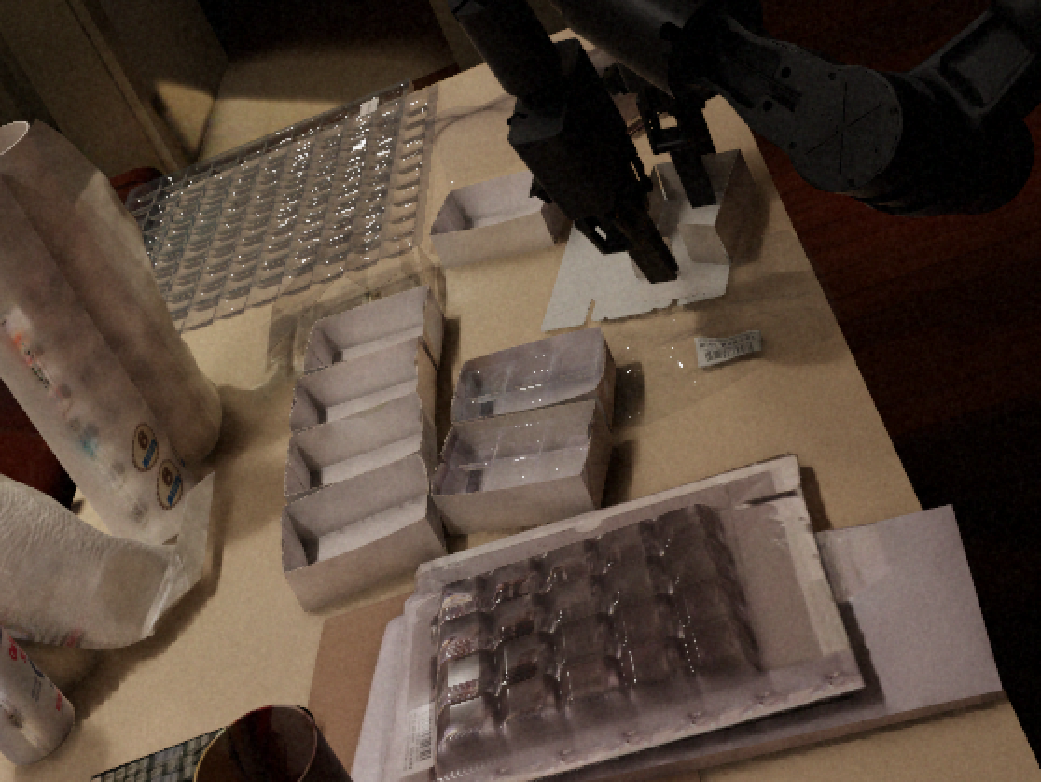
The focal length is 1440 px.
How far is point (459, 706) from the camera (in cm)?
89.1
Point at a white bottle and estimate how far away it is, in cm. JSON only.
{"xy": [28, 704], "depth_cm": 108.6}
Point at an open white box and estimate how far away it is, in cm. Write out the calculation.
Position in the image: (370, 445)
Endpoints: (287, 457), (436, 435)
Apparent span = √((436 - 287)² + (457 - 435)²) = 151 px
True span ≈ 13.0 cm
Depth = focal length × true span / apparent span = 1440 × 13.0 / 151 = 124.0 cm
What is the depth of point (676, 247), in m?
1.282
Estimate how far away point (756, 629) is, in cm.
85.9
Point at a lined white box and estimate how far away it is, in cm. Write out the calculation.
Position in the image: (605, 394)
Endpoints: (458, 373), (615, 379)
Apparent span = √((615 - 458)² + (379 - 373)²) = 157 px
True span ≈ 13.2 cm
Depth = focal length × true span / apparent span = 1440 × 13.2 / 157 = 121.1 cm
